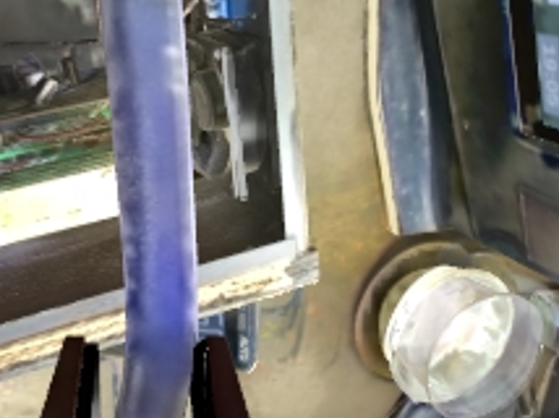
* **range to the clear plastic cup located at [523, 340] (m):** 0.613
* **point [53, 168] distance from lens (m):** 0.341
* **straight-line distance point [163, 288] to the clear plastic cup located at [523, 340] (m):** 0.514
* **sensor-to-point [547, 84] distance (m):** 0.427
